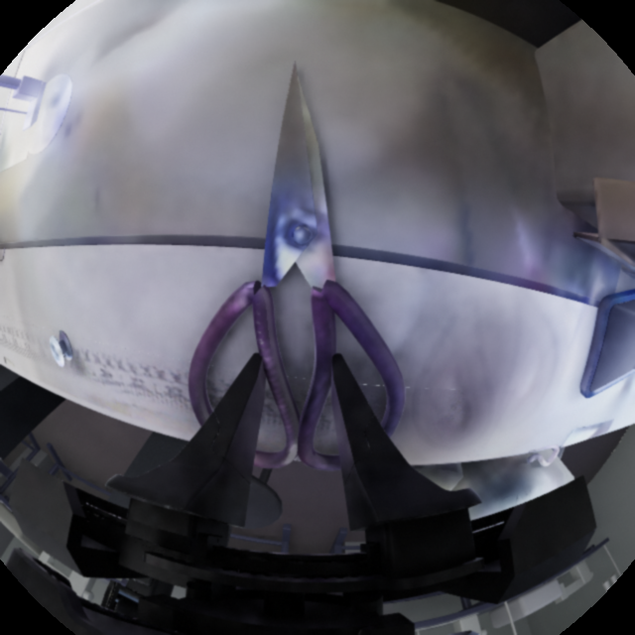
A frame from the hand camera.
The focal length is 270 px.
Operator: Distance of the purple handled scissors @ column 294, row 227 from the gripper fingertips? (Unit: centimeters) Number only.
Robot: 5.6
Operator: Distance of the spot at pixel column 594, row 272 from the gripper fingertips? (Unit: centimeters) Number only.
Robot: 18.1
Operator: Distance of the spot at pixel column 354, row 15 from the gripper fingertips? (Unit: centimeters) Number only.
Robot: 16.2
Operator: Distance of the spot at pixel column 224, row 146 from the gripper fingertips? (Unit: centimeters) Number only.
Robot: 9.6
